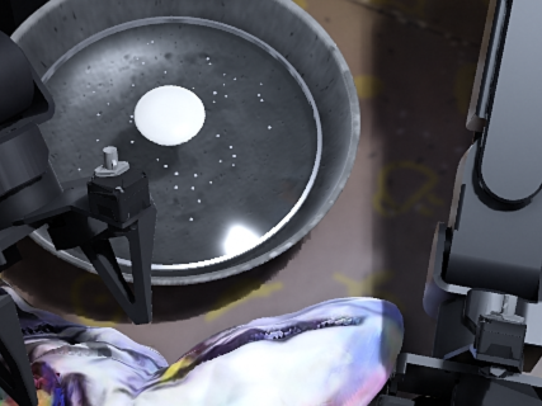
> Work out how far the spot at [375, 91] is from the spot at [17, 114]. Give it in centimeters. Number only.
38.3
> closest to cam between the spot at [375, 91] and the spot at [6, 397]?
spot at [6, 397]
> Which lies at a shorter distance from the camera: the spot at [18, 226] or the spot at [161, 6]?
spot at [18, 226]
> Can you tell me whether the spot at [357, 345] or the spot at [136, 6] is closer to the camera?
spot at [357, 345]
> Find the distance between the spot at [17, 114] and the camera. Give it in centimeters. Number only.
84.4
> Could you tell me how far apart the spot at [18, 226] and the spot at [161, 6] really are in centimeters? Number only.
36.9
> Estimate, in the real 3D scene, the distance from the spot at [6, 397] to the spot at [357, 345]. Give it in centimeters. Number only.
23.6
